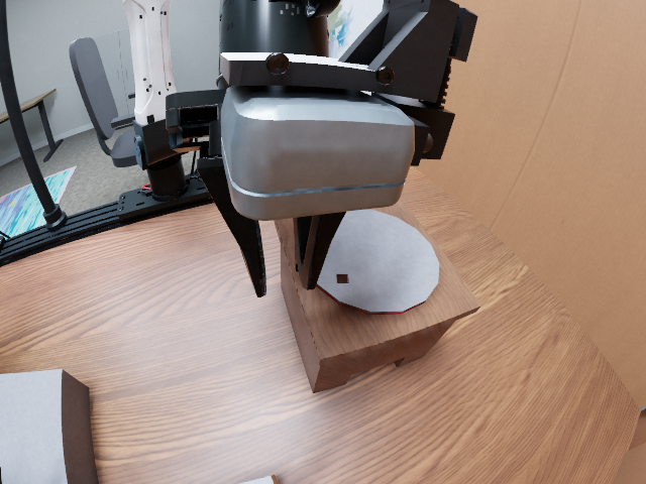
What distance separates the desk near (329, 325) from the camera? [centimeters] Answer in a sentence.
The z-distance from the camera to the desk near (329, 325) is 18.5 centimetres.
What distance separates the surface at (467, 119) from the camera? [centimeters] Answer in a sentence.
Along the camera's viewing axis, the surface at (467, 119) is 46.9 centimetres out.
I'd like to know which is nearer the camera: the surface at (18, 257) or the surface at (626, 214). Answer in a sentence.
Weighing the surface at (18, 257) against the surface at (626, 214) for camera distance, the nearer is the surface at (626, 214).
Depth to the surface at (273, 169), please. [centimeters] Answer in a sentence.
The surface at (273, 169) lies at roughly 4.8 centimetres from the camera.
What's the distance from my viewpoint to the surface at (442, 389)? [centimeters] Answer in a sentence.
The camera sees the surface at (442, 389) at a depth of 26.1 centimetres.
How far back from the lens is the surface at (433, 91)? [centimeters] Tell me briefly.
The surface at (433, 91) is at a depth of 6.0 centimetres.
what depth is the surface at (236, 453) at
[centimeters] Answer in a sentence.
The distance from the camera to the surface at (236, 453) is 19.8 centimetres.
